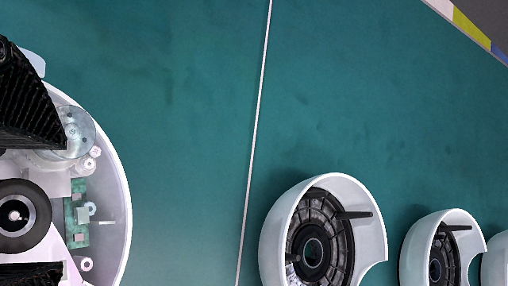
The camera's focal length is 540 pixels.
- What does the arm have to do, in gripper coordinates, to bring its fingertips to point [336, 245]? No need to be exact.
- The fingertips will meet point [336, 245] after a gripper-frame move of 0.13 metres right, 0.03 metres down and 0.26 metres forward.
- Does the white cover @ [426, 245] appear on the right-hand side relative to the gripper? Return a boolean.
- true
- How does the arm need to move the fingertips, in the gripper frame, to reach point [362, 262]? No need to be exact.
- The move is 0.15 metres right, 0.05 metres down and 0.27 metres forward.
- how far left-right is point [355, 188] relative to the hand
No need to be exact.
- 0.14 metres right, roughly.
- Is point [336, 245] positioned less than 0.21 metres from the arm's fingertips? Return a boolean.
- false
